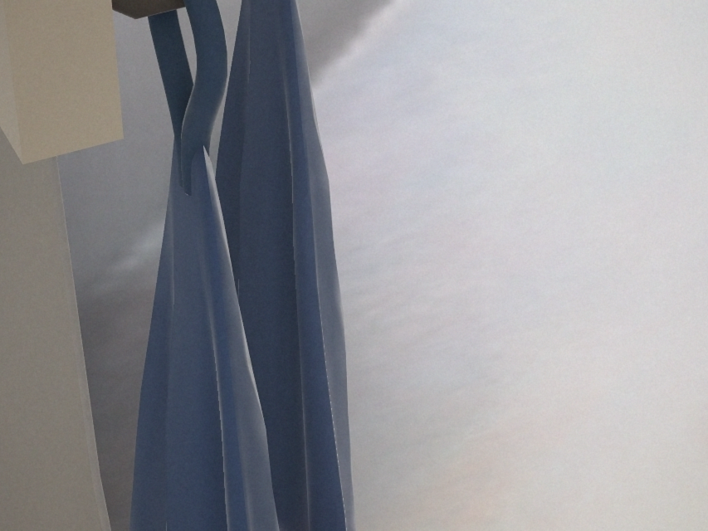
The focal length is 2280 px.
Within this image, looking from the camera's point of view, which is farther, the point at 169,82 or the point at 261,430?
the point at 261,430

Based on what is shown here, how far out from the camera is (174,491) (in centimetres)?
32.9

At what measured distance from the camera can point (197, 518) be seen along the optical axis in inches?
12.90

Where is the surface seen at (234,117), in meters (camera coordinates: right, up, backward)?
(-0.020, 0.024, -0.376)

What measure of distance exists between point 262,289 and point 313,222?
0.086 feet

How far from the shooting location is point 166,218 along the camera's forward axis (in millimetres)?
309

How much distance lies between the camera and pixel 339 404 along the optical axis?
38.0 cm

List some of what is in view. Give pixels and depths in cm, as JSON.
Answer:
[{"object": "blue hanging cloth", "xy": [182, 422], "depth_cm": 32.0}]

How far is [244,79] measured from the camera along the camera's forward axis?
36.7 centimetres

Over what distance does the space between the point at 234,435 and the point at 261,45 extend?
0.243 feet

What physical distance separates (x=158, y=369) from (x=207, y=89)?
0.069m

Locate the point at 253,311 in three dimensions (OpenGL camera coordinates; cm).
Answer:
(-1.7, -0.8, -38.3)

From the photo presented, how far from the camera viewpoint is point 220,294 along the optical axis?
0.975 feet

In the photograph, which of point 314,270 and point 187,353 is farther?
point 314,270

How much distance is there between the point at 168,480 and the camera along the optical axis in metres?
0.329

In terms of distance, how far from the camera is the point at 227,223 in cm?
39.6
